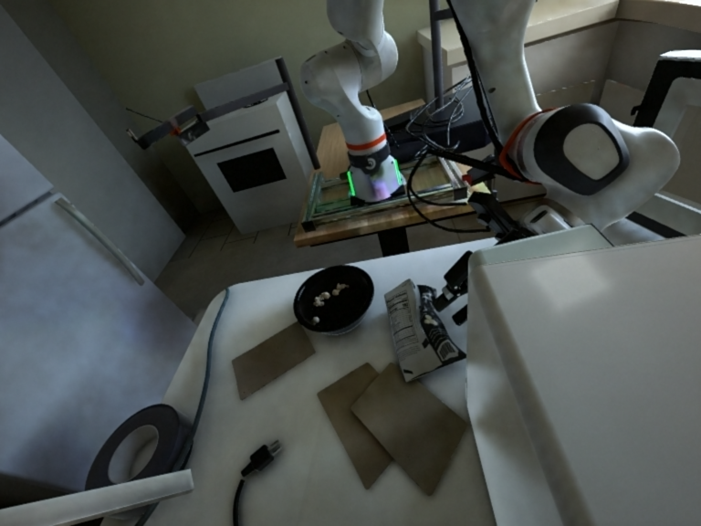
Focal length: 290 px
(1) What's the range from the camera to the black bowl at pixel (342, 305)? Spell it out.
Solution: six hundred fifty millimetres
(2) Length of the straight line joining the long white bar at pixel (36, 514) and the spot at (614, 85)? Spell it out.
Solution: two thousand one hundred thirty-one millimetres
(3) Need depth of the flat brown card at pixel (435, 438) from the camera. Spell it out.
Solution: four hundred sixteen millimetres
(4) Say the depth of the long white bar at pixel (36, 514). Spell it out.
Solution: two hundred fifty-nine millimetres
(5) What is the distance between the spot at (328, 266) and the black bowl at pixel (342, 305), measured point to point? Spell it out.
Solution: one thousand three hundred seventeen millimetres
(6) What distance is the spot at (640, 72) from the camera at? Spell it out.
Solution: one thousand two hundred three millimetres
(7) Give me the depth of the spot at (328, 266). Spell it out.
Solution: one thousand nine hundred fifty-eight millimetres
